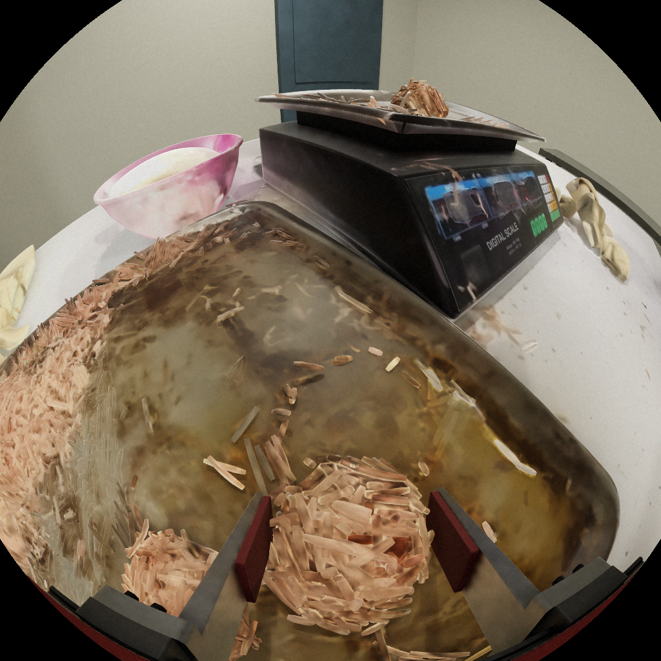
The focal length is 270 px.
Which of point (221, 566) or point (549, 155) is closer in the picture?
point (221, 566)

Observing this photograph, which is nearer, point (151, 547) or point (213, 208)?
point (151, 547)

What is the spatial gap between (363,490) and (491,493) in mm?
84

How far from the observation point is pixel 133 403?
0.14 meters

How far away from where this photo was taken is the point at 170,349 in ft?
0.53

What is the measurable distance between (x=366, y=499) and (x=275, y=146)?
30.6cm

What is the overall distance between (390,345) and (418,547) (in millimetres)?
117

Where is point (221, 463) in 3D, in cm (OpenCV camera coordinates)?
(-5.5, 6.7, 11.7)

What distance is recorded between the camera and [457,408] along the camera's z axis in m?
0.14

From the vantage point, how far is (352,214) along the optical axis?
0.20 meters

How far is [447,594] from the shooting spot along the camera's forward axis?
78 mm

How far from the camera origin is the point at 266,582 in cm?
7.5

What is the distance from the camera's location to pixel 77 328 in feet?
0.55

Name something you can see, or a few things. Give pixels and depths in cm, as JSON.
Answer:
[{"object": "shredded filling ball", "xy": [324, 536], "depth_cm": 6.9}, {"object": "metal scale pan", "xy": [363, 108], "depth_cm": 12.7}]

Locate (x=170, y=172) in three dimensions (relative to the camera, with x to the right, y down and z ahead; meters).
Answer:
(-0.155, -0.153, 0.197)

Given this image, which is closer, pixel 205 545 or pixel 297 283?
pixel 205 545

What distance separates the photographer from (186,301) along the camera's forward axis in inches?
7.43

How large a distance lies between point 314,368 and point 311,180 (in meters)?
0.17
